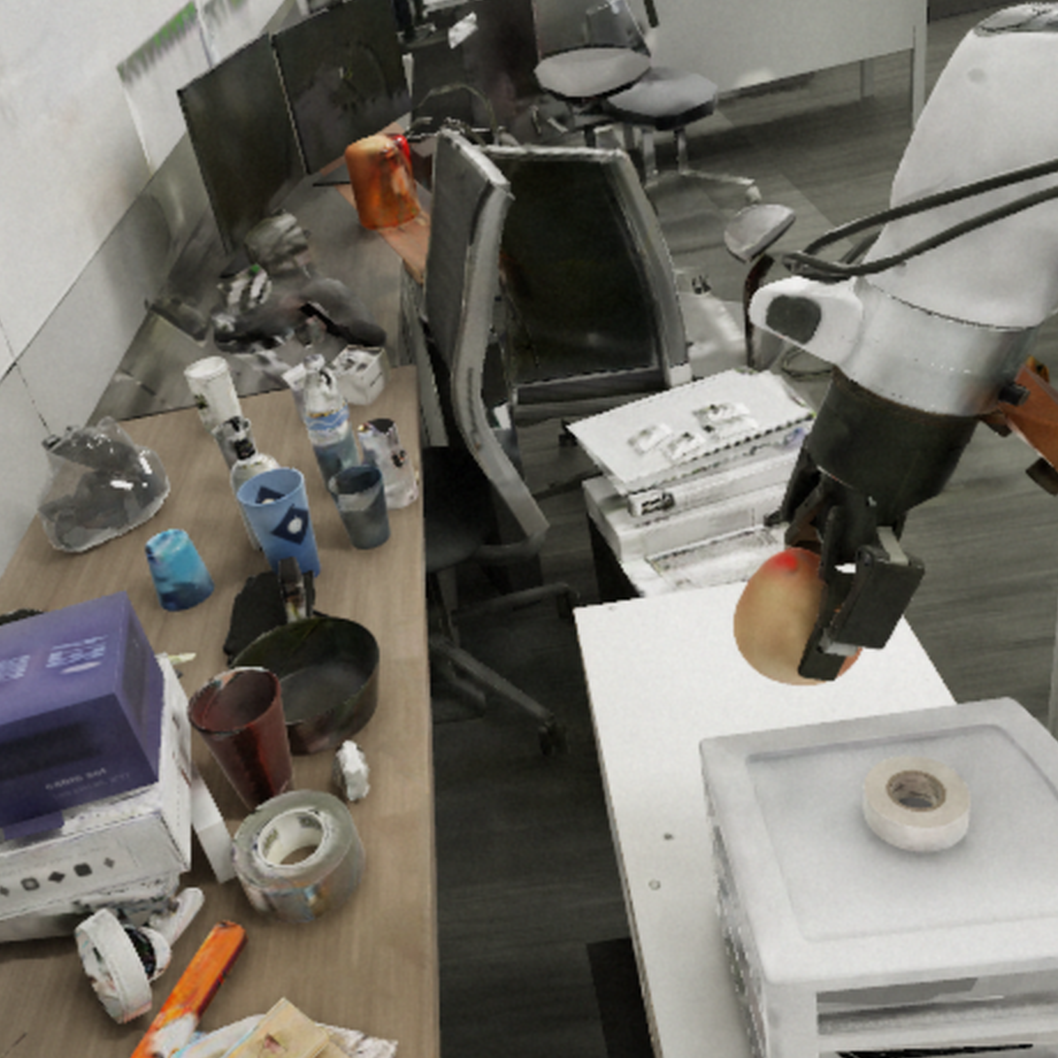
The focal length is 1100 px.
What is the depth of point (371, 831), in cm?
104.3
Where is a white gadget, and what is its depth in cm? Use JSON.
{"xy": [106, 948], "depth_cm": 88.9}
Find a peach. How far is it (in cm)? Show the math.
Position in the image: (778, 647)
Edge pixels: (775, 554), (781, 683)
Size in pixels = √((781 - 775)² + (683 - 554)²) = 129 px
Physical size ≈ 7.6 cm
Depth = focal length · physical size / size in pixels = 1100 · 7.6 / 129 = 64.8 cm
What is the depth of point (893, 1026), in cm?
58.3
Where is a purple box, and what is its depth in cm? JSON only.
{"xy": [93, 709], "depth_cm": 90.1}
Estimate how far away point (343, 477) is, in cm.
145.4
